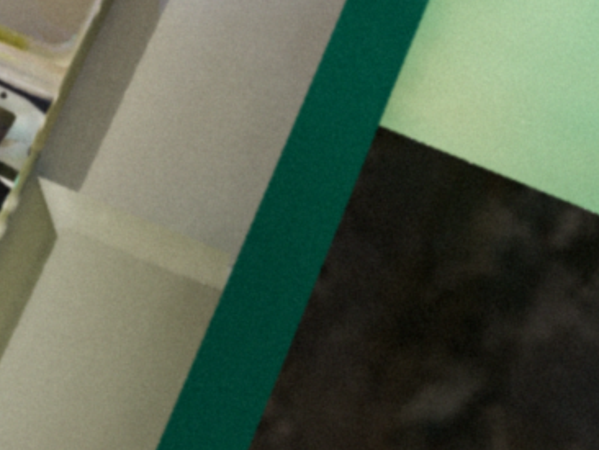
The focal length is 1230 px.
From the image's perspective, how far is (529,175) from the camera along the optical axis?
12.860 ft

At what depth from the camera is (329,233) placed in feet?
4.34

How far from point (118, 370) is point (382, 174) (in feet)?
7.55

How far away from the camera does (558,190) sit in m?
3.94

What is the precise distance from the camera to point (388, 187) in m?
3.94

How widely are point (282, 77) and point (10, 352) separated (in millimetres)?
580

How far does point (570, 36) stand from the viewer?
3.09 metres

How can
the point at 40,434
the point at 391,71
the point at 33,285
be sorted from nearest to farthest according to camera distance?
the point at 391,71 < the point at 40,434 < the point at 33,285

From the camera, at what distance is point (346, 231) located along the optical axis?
12.741ft

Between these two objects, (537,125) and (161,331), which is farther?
(537,125)

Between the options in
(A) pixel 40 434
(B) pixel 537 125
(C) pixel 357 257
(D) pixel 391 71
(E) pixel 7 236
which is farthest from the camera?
(C) pixel 357 257

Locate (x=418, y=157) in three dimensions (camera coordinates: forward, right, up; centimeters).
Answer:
(398.0, 38.2, 21.6)

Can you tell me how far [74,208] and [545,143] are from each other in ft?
7.41

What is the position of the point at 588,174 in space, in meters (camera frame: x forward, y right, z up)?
(3.750, 0.878, 0.154)

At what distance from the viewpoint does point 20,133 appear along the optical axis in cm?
235.5

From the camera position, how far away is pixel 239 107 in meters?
1.87

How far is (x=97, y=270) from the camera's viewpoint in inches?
70.00

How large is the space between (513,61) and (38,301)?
1.89m

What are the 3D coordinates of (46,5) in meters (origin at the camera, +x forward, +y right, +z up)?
(3.208, -0.652, 0.564)

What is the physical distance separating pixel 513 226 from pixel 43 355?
2451mm

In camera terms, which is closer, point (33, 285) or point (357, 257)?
point (33, 285)

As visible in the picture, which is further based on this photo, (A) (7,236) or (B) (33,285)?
(B) (33,285)

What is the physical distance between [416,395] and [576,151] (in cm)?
87.7
